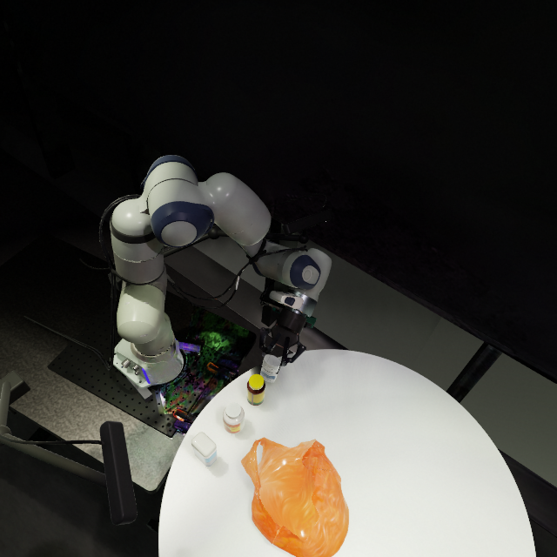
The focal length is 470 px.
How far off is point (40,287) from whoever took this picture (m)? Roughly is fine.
1.6 meters
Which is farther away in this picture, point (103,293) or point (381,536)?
point (103,293)
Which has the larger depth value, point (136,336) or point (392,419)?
point (392,419)
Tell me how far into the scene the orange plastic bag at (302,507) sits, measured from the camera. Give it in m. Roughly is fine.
1.1 meters
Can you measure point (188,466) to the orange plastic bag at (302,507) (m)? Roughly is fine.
0.3 meters
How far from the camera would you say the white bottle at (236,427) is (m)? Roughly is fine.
1.2 meters
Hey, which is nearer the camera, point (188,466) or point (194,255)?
point (188,466)
